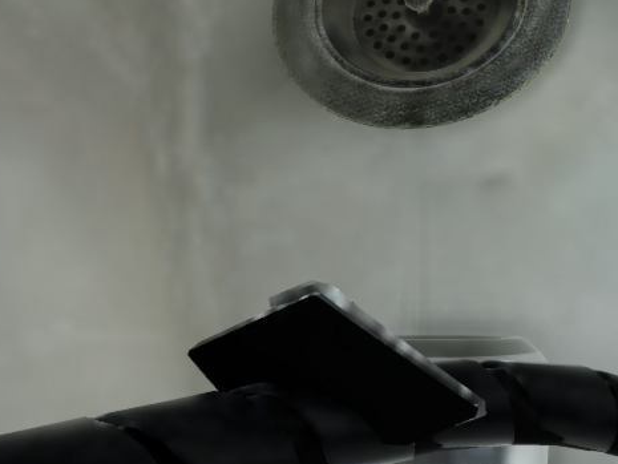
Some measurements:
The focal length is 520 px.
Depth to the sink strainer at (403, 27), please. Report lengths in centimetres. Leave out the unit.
19.6
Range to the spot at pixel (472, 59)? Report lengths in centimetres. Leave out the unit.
17.2
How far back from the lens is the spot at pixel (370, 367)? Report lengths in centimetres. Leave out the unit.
4.3
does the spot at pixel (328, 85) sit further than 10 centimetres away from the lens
yep
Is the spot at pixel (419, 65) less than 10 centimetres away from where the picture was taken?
nope
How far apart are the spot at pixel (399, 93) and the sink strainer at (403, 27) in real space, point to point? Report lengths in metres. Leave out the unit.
0.043
